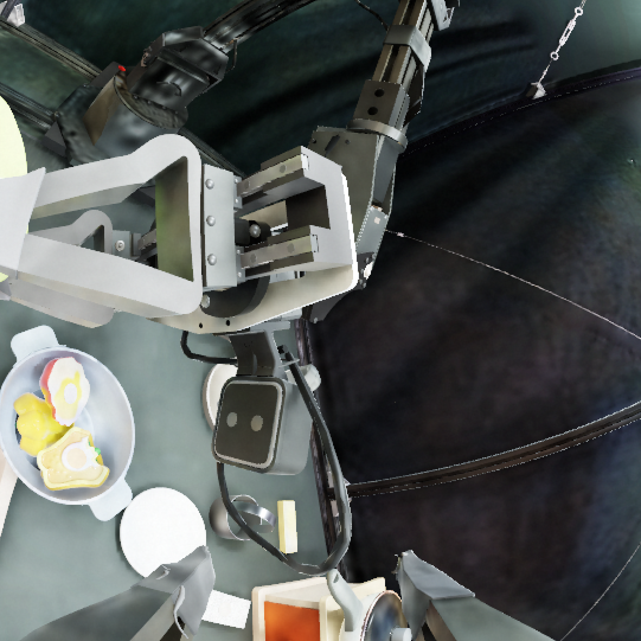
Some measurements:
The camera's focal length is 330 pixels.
What's the spatial distance between the surface at (282,627) and the surface at (486,388)?
a: 9.7 in
b: 45.7 in
c: 27.3 in
d: 16.3 in
d: 16.3 in
Now find how far the surface at (412,322) is from the surface at (597,301).
a: 23.7 in
b: 11.8 in
b: 11.8 in
I'd like the distance from the camera to the surface at (486,388).
a: 16.4 in
b: 33.6 in
c: 8.0 in
a: 16.4 in
Between the yellow block seen at (284,530) and the surface at (412,322), which is further from where the shot was taken?
a: the surface at (412,322)
b: the yellow block seen at (284,530)
a: the surface at (412,322)
what is distance of the surface at (364,465) to the camera
a: 3.1 in
b: 19.0 in
c: 5.6 in
d: 10.3 in
b: 19.0 in
Is the surface at (83,220) or the surface at (36,358) the nearer one?
a: the surface at (83,220)
b: the surface at (36,358)
a: the surface at (83,220)
What distance is the surface at (282,627) from the camera at?
a: 20.9 in
b: 10.1 in
c: 89.4 in
d: 43.2 in
b: 10.1 in
